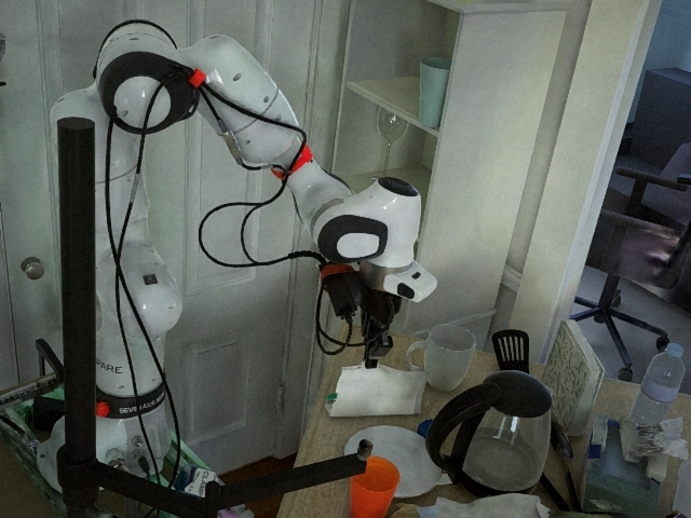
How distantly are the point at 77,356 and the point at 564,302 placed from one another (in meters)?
1.32

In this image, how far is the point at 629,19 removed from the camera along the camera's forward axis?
156.4 centimetres

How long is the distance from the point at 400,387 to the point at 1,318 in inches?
37.77

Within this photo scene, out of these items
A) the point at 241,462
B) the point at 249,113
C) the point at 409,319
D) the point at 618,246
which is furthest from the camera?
the point at 618,246

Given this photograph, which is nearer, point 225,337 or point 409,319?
point 409,319

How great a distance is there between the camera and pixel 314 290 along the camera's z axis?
2376 mm

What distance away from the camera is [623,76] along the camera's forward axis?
1.61 meters

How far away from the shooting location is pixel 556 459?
1.45 meters

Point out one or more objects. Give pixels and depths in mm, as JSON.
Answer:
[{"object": "white patterned napkin holder", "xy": [570, 400], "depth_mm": 1485}, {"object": "glass electric kettle", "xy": [490, 424], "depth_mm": 1275}, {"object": "office chair", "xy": [610, 248], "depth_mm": 3071}, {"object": "black slotted spatula", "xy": [502, 364], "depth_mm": 1657}]

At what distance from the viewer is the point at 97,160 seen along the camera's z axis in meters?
1.06

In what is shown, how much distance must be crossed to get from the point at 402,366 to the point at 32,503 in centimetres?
73.5

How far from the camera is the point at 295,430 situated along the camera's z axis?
8.610ft

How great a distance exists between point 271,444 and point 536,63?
153.3cm

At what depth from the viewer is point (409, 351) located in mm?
1561

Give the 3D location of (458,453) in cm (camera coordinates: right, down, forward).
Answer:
(18.9, 32.6, 132.6)

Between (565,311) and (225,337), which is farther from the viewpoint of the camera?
(225,337)

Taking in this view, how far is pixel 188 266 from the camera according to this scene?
6.892ft

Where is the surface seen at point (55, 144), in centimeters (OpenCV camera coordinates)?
(-38.8, -15.4, 106.0)
